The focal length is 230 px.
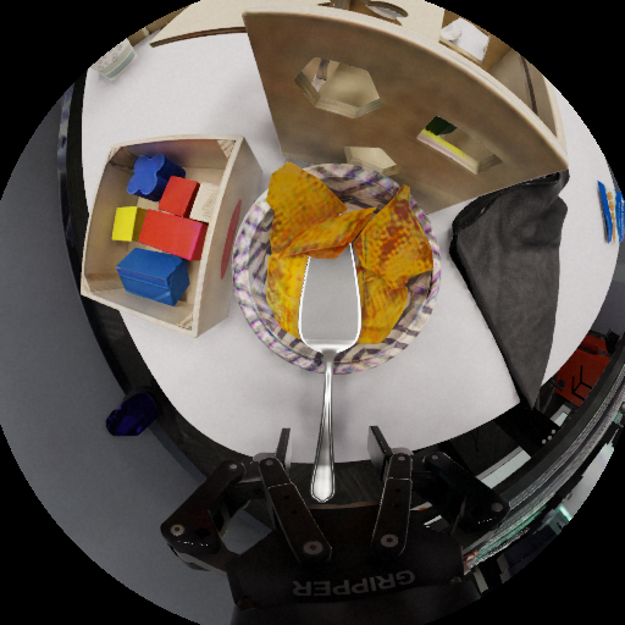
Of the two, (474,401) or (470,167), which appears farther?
(474,401)

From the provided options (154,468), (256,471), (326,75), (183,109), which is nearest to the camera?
(256,471)

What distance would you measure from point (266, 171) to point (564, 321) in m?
0.447

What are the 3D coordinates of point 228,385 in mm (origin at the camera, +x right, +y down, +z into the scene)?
(-81, 70, 204)

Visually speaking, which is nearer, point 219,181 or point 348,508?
point 348,508

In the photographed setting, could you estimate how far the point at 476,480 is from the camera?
6.5 centimetres

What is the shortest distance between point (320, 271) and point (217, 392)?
0.155 metres

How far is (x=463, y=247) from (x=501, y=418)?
42.5cm

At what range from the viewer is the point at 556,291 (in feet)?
0.565

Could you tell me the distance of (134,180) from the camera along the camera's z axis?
12.3 centimetres

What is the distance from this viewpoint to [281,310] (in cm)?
16.5

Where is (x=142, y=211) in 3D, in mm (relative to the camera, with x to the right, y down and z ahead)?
(-148, -87, 146)

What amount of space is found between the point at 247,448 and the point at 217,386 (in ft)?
0.283

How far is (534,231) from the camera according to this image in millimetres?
153

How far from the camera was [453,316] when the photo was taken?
0.192 m

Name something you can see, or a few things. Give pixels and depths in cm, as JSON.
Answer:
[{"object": "long red block", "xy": [186, 232], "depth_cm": 14.3}, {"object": "steel cake server", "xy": [321, 310], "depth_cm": 16.2}, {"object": "corn chip", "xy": [321, 233], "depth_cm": 15.2}, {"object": "long blue block", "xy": [156, 282], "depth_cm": 14.2}, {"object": "black towel", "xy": [521, 239], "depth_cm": 16.6}]

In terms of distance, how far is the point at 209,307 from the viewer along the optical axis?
0.463 ft

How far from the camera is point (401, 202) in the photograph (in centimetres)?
12.9
